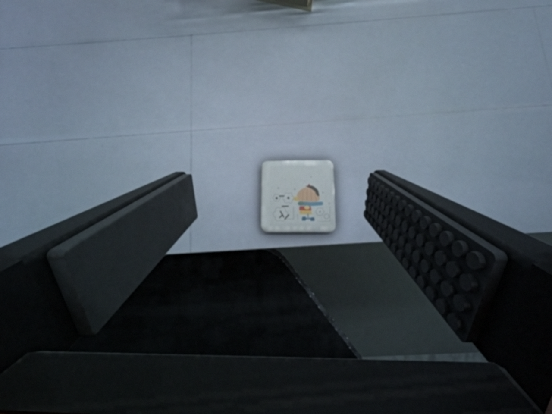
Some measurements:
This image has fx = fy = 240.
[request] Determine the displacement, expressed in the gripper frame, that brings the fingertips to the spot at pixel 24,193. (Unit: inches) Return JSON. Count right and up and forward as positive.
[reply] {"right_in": -8.4, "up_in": -1.1, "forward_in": 2.8}
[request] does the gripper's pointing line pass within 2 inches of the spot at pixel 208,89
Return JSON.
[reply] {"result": false}
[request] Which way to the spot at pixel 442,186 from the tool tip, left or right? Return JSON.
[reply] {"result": "right"}
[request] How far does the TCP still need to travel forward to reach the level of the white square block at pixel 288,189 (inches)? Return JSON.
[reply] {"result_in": 2.6}
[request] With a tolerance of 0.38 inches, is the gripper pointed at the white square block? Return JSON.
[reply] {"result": false}
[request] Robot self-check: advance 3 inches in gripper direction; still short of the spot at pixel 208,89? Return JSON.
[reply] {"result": true}
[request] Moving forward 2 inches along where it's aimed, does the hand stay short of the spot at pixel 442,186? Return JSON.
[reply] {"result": true}
